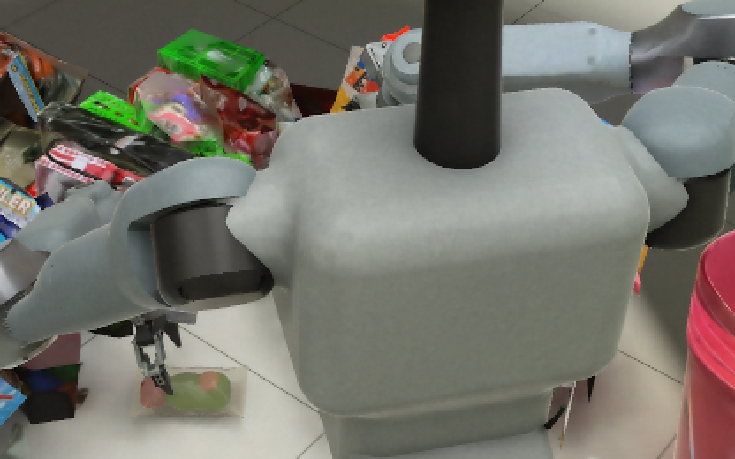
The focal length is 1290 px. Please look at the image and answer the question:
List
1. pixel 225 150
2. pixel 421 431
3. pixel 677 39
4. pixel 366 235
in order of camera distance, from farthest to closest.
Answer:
pixel 225 150
pixel 677 39
pixel 421 431
pixel 366 235

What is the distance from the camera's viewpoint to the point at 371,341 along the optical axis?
1.07 meters

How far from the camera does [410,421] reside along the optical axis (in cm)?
118.3

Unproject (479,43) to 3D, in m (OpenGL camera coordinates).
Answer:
(0.087, 0.145, -1.016)

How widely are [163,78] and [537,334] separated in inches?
47.16

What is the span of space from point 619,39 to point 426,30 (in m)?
0.51

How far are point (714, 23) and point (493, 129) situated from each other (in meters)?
0.47

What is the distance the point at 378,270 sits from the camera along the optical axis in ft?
3.34

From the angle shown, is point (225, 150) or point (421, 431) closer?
point (421, 431)

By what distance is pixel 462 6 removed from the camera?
1.00 metres

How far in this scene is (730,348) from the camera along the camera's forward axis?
154.9 centimetres

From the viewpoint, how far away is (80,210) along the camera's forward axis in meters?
1.53

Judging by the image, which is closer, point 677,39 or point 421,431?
point 421,431

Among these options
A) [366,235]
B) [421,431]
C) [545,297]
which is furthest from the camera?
[421,431]

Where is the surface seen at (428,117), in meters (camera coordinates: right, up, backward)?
(0.049, 0.091, -1.056)

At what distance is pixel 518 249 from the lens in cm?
104.2

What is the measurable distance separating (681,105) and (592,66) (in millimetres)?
318

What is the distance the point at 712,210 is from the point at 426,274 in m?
0.29

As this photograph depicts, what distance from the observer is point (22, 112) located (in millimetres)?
2248

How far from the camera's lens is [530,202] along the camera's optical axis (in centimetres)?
104.4

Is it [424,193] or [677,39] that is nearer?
[424,193]

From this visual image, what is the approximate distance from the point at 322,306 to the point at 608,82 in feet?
1.91

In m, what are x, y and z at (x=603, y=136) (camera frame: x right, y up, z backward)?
(0.201, 0.079, -1.118)
